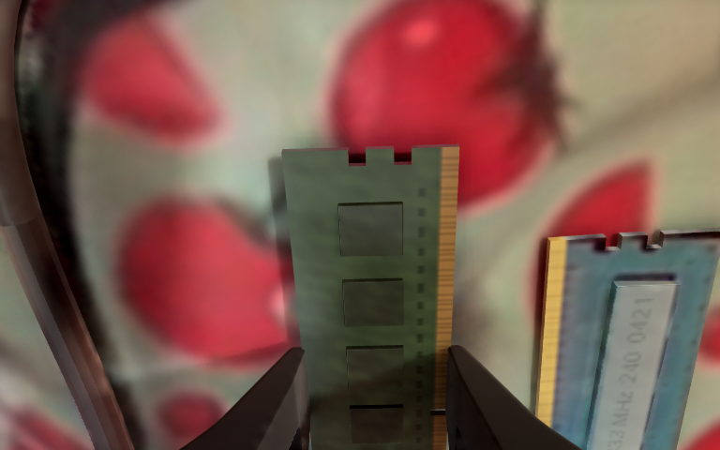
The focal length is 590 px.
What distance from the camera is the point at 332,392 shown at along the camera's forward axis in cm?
11.2

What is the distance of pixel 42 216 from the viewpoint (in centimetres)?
10.1

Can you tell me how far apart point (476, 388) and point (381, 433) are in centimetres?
3.6

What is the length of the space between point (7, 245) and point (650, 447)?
12.9 cm

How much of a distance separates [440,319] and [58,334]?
6.9 centimetres

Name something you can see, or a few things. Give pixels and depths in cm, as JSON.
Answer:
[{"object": "green ram stick", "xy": [394, 303], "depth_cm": 10.1}]

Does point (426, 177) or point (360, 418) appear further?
point (360, 418)

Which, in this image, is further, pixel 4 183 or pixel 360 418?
pixel 360 418

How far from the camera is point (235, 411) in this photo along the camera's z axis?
8.1 cm

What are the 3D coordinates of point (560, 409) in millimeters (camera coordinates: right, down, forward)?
(40, 37, 119)

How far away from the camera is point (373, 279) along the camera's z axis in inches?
3.93

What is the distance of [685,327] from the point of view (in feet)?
0.36

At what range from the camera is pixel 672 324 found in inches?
4.30

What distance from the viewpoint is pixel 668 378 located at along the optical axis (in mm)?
115

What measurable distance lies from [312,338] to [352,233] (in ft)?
0.08

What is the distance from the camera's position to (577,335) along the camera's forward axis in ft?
0.36

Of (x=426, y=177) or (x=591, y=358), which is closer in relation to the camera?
(x=426, y=177)

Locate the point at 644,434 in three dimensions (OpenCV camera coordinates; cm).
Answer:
(5.8, 4.3, 12.1)
